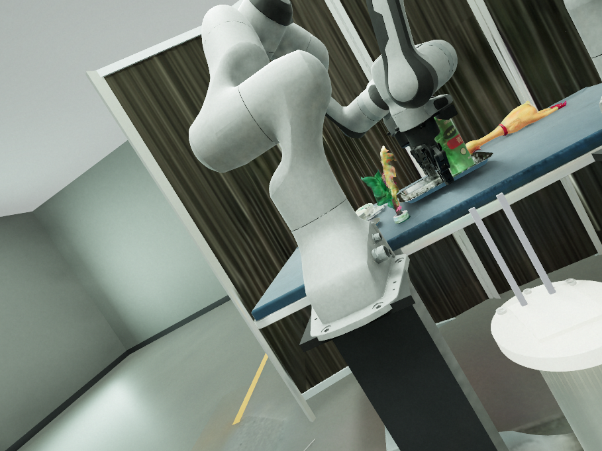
The z-distance from the camera to the colorful toy @ (380, 187) is 82.0 cm.
The distance from the camera to the yellow rubber chicken @ (518, 114) is 105.0 cm.
Looking through the camera, the spot at (420, 103) is about 65.4 cm away.
Between the metal tray @ (407, 194) and the spot at (385, 252), the one that comes first in depth is the spot at (385, 252).
Seen from the camera, the spot at (471, 389) lies at a depth of 62.5 cm.
The picture puts the spot at (403, 8) at a depth of 59.7 cm.
The spot at (312, 337) is at a depth of 46.8 cm.
The distance from the camera to the spot at (318, 233) is 51.6 cm.
